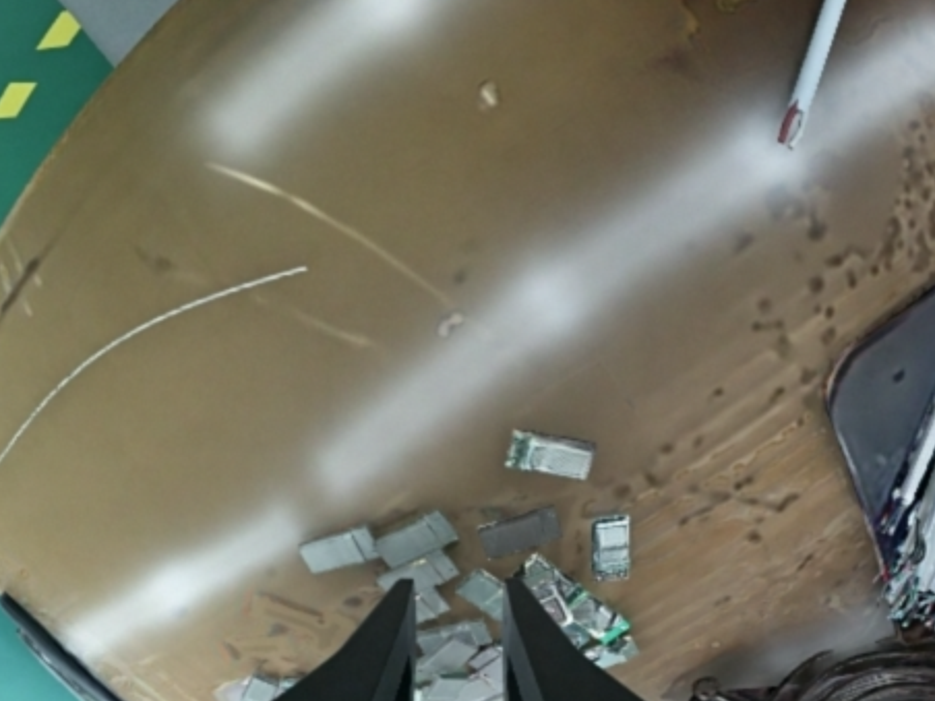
finger alignment to the dark tweezers (mm) = left: 123; down: 67
TCP centering move for point (352, 362) (mm) = left: 20; up: 42
side shift to align with the small silver rectangular module seen at (615, 563) (mm) = right: 34
point (571, 15) offset above or below gripper aim (wrist camera) (mm) = up: 105
